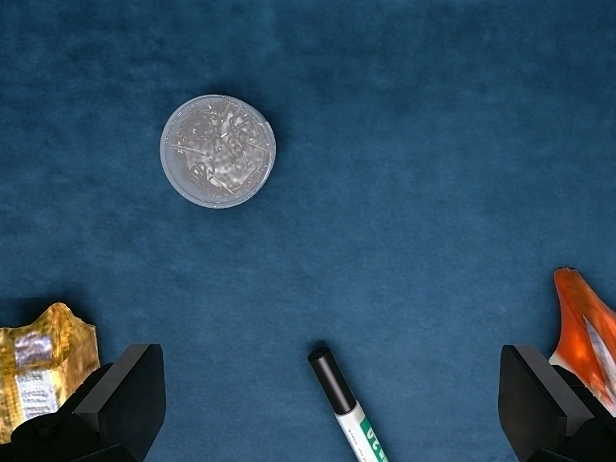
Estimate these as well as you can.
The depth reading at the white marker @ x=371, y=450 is 349 millimeters.
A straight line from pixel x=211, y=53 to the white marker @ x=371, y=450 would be 248 millimeters long.
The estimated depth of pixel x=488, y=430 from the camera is 361 millimeters.
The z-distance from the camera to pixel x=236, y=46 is 321 millimeters.
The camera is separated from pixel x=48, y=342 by 324 millimeters.
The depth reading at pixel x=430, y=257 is 341 millimeters.
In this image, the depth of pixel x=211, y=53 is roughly 323 millimeters.
